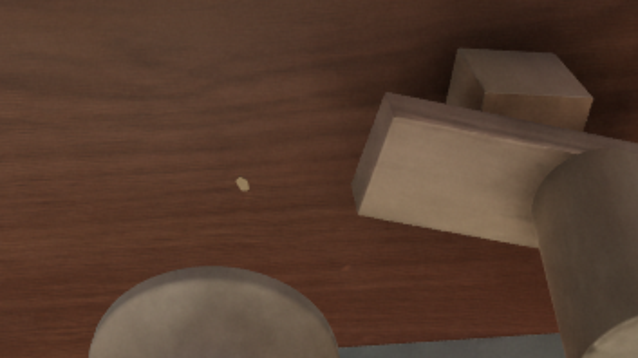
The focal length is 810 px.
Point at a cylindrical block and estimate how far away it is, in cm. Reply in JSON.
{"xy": [633, 286], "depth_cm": 15.2}
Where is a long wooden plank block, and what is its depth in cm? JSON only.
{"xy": [405, 167], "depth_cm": 19.8}
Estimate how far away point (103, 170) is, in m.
0.25
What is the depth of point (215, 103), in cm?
23.6
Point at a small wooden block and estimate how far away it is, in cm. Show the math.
Location: (478, 71)
Opposite edges: (453, 69), (592, 97)
Apparent size = √((592 − 453)² + (97 − 69)²) = 142 px
Actual size ≈ 3.8 cm
Depth = focal length × actual size ÷ apparent size = 810 × 3.8 ÷ 142 = 21.7 cm
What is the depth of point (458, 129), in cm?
19.3
